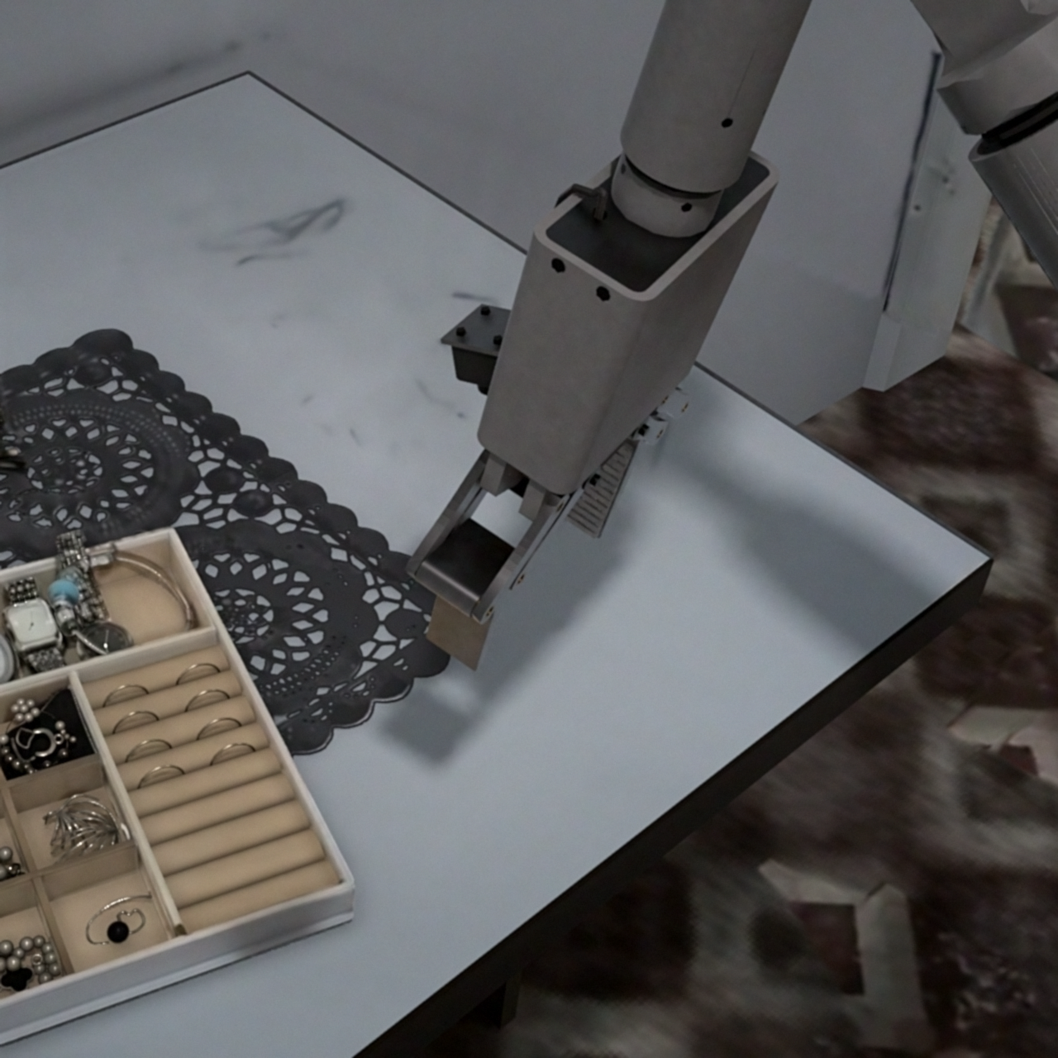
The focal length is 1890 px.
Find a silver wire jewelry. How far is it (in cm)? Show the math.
Pixel: (53, 813)
Opposite edges: (53, 833), (112, 813)
Span in pixels = √((112 − 53)² + (833 − 813)²) = 62 px
Physical span ≈ 2.4 cm
Distance from the camera = focal length × physical span ÷ span in pixels = 1890 × 2.4 ÷ 62 = 73.2 cm
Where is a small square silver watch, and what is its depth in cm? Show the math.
Pixel: (32, 620)
Opposite edges: (9, 638), (52, 617)
Span in pixels = √((52 − 9)² + (638 − 617)²) = 48 px
Physical span ≈ 2.1 cm
Distance from the camera = focal length × physical span ÷ span in pixels = 1890 × 2.1 ÷ 48 = 82.7 cm
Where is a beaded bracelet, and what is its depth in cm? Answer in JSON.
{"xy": [59, 593], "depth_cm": 83.5}
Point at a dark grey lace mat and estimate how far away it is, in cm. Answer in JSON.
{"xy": [159, 500], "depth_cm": 92.9}
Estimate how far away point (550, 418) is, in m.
0.62
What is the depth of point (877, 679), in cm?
91.9
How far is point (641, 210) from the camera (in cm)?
59.0
